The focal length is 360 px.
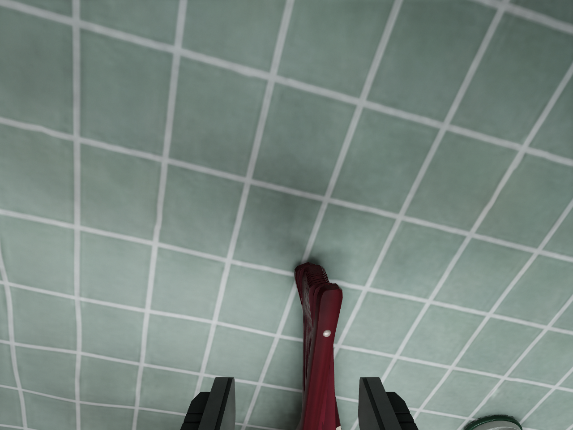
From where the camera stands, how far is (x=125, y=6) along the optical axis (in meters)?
0.134

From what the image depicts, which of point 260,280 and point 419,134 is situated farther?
point 260,280

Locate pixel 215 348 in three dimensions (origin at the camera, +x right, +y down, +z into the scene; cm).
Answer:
(-4.4, 8.2, 22.5)

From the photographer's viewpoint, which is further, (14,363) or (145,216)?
(14,363)

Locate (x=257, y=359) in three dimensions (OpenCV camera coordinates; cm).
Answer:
(-1.8, 9.1, 23.0)

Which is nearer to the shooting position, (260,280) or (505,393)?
(260,280)

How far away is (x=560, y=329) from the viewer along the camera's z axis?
218mm

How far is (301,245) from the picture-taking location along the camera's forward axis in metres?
0.187

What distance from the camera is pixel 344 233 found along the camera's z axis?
18.4 cm

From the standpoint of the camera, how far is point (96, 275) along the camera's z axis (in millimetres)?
195

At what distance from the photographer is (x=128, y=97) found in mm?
151

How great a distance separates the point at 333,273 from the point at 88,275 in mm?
131

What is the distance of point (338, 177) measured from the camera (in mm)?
169

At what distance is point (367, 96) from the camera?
15.1 centimetres

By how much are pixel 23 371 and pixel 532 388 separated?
1.094ft

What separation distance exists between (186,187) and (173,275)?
5.4 cm

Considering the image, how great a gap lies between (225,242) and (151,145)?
59 mm
